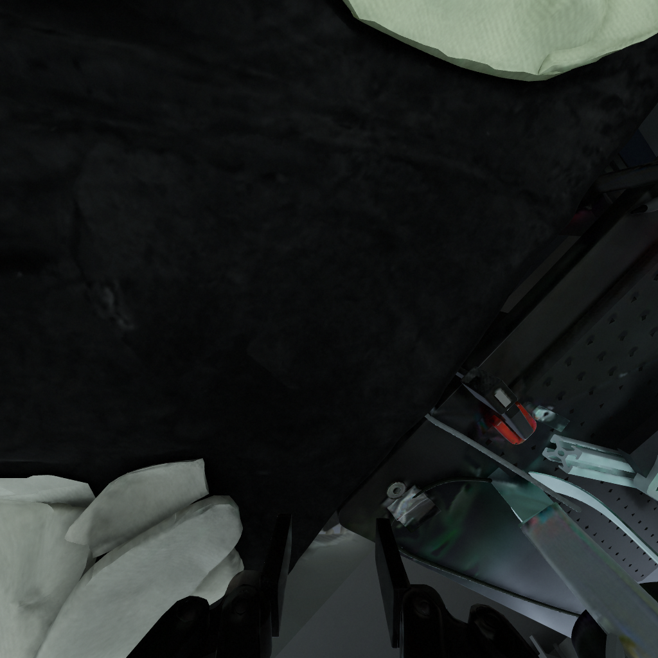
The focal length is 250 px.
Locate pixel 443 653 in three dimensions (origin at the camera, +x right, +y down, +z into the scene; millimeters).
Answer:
(33, 93, 72)

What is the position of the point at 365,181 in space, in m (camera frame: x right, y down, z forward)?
(0.021, -0.084, 0.143)

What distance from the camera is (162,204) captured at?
0.130m

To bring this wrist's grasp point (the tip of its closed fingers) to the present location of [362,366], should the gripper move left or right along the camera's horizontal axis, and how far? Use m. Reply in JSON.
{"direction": "right", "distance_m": 0.021}

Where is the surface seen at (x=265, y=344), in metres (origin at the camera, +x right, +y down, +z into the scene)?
(-0.040, 0.010, 0.158)

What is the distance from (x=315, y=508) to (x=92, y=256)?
22.9 centimetres

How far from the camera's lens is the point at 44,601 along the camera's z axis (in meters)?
0.129

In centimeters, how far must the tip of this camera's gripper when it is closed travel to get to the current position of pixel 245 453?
7.6

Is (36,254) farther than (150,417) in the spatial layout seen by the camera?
No

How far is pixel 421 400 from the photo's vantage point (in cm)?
18.4

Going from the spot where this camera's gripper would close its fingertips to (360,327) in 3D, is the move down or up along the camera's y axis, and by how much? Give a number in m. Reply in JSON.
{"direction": "up", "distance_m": 0.106}

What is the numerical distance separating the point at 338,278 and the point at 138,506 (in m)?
0.188

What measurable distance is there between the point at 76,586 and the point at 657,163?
470 millimetres

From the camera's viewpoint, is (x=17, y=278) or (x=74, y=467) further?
(x=74, y=467)

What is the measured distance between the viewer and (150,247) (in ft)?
0.439

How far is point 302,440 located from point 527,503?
0.785 feet

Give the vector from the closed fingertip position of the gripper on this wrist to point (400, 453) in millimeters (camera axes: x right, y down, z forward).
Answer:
(66, 15, 109)

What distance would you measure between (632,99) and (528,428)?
234 millimetres

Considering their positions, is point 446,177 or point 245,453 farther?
point 245,453

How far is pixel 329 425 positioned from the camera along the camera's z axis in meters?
0.180

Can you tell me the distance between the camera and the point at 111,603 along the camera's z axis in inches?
5.02

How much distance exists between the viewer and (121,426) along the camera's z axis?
0.508 feet

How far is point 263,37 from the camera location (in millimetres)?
118

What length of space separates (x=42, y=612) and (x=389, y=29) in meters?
0.333

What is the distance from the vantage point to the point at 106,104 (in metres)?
0.115
